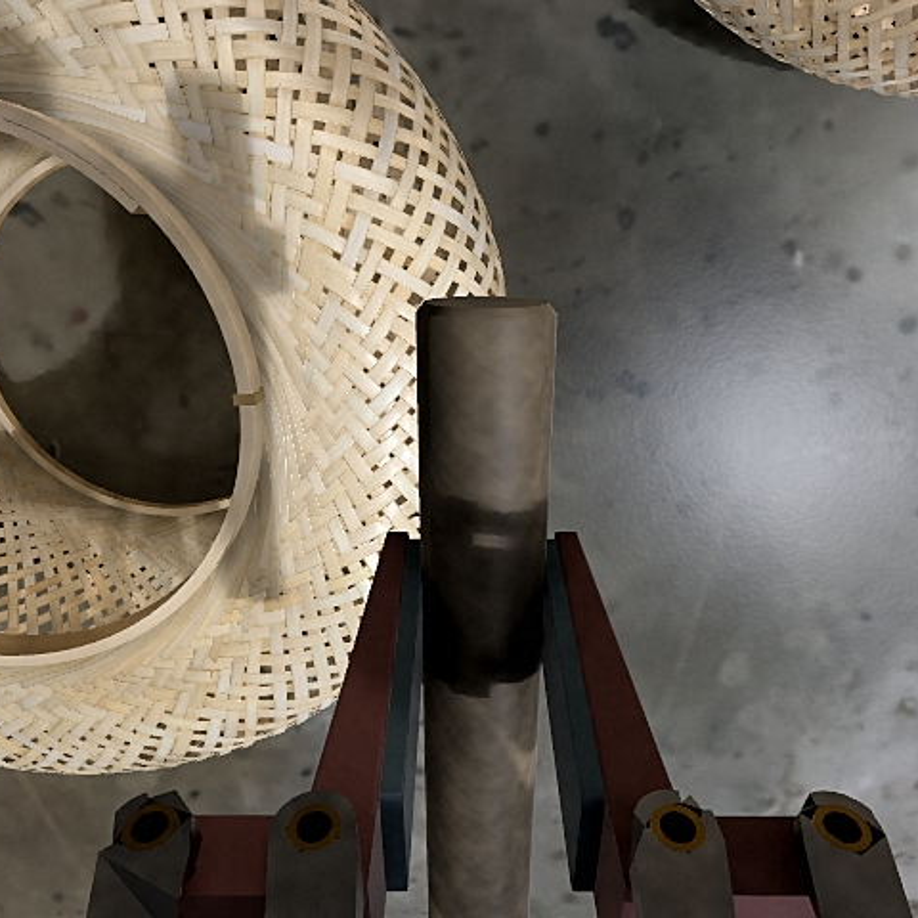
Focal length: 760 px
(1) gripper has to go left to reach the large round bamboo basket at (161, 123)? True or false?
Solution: true
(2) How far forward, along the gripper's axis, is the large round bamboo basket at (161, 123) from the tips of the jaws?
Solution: 18.1 centimeters
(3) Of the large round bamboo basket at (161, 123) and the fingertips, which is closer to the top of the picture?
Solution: the large round bamboo basket at (161, 123)
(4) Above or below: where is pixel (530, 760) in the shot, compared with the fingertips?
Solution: below
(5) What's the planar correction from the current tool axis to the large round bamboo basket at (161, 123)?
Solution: left 11.4 centimeters, then up 7.1 centimeters
